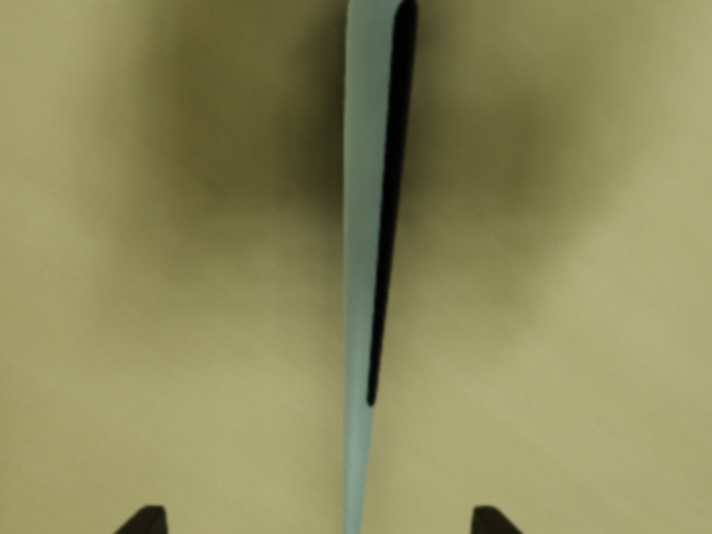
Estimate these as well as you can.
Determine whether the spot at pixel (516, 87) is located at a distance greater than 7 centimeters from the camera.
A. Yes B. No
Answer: A
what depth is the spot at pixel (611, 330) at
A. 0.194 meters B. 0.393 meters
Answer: A
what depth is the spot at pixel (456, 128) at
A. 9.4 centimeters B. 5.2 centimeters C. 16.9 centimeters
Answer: C
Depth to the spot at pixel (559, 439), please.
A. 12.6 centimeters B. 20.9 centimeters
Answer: B
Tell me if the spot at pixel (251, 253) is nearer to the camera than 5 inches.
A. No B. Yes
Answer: A
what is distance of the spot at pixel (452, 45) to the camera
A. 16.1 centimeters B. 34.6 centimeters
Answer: A
